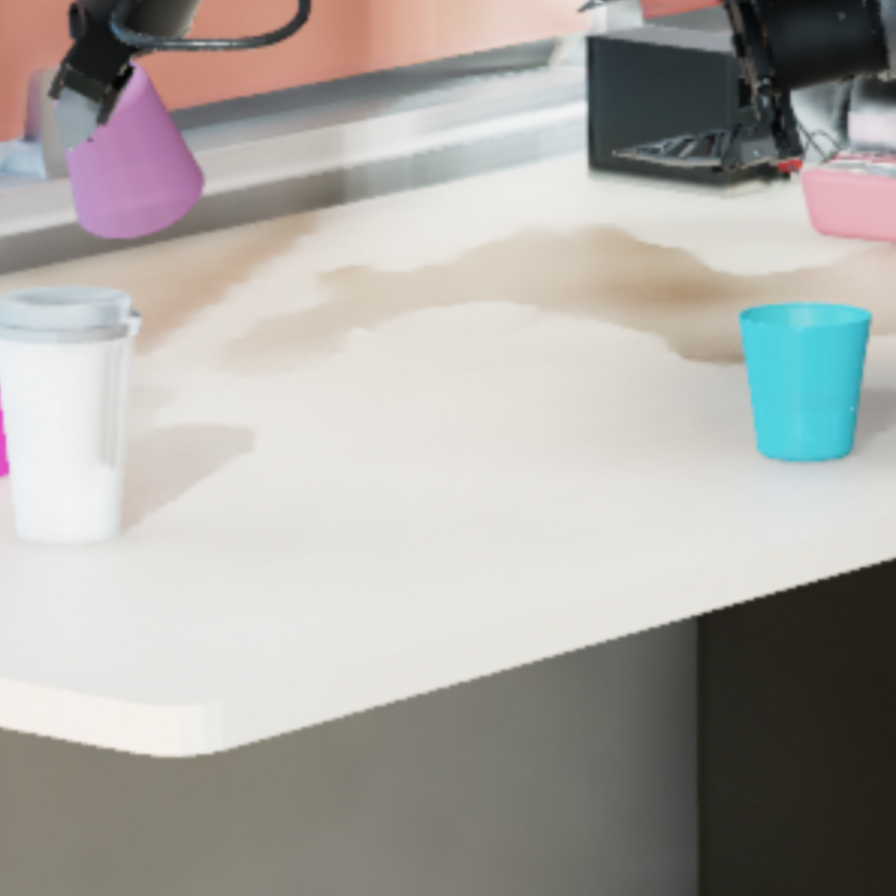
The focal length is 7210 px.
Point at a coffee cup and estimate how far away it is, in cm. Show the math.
Location: (82, 426)
Edges: (63, 286), (63, 543)
Size in pixels = 543 − 286 = 257 px
Actual size ≈ 14.0 cm
Distance from the camera = focal length × actual size ÷ size in pixels = 7210 × 14.0 ÷ 257 = 392.8 cm
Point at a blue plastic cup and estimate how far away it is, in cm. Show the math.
Location: (813, 393)
Edges: (748, 381), (862, 381)
Size in pixels = 862 − 748 = 114 px
Actual size ≈ 6.5 cm
Distance from the camera = focal length × actual size ÷ size in pixels = 7210 × 6.5 ÷ 114 = 411.1 cm
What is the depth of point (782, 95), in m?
4.13
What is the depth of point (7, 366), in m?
3.91
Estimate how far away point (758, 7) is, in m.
4.12
